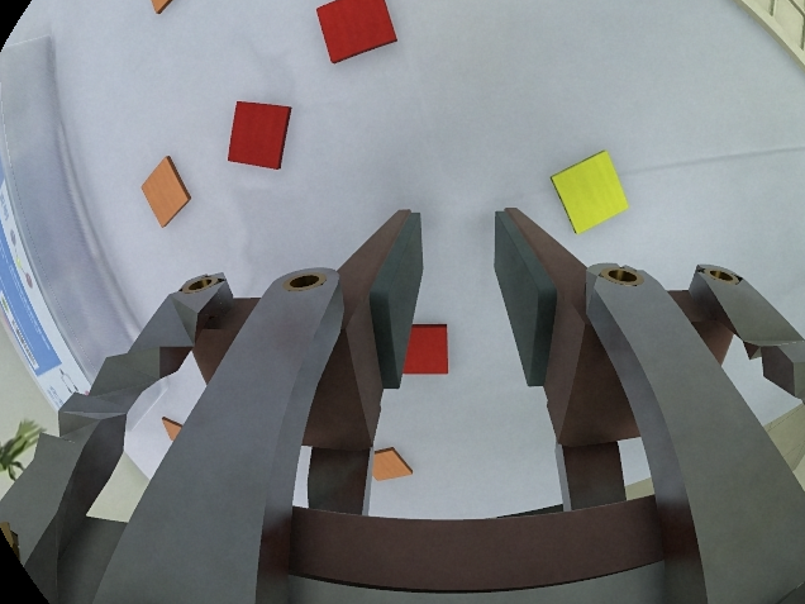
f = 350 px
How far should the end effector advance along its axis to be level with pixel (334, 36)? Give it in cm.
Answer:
The along-axis distance from the fingertips to pixel (334, 36) works out to 2.6 centimeters.
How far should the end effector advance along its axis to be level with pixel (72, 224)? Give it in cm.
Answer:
The along-axis distance from the fingertips to pixel (72, 224) works out to 1.4 centimeters.
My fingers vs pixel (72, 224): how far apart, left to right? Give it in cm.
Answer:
Relative to the jaws, the side-to-side position of pixel (72, 224) is 22.4 centimeters left.
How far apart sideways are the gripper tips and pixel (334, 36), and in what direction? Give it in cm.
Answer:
Taken left-right from the claw, pixel (334, 36) is located 4.6 centimeters left.
